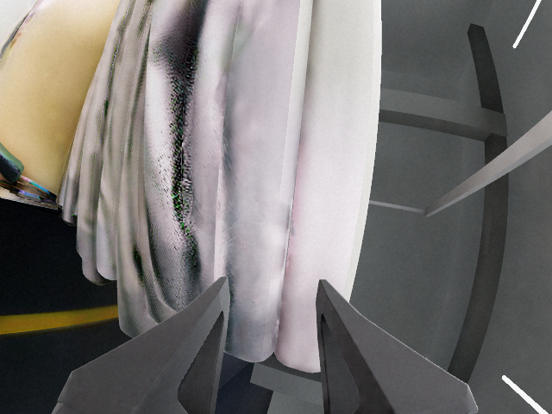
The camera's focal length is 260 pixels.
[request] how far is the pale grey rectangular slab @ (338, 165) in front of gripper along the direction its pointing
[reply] 0.028 meters.
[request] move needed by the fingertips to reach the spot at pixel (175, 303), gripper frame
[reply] Left: 0.069 meters, down: 0.051 meters, forward: 0.034 meters.
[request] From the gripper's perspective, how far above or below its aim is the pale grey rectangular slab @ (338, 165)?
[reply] Up: 0.047 meters.
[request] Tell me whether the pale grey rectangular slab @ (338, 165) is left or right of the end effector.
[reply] Right.
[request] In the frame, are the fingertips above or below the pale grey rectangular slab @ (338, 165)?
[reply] Below.
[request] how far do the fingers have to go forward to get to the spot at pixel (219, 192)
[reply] 0.038 meters.
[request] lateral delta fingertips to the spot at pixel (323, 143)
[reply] Right: 0.022 meters.
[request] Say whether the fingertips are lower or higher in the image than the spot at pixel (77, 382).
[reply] Higher.
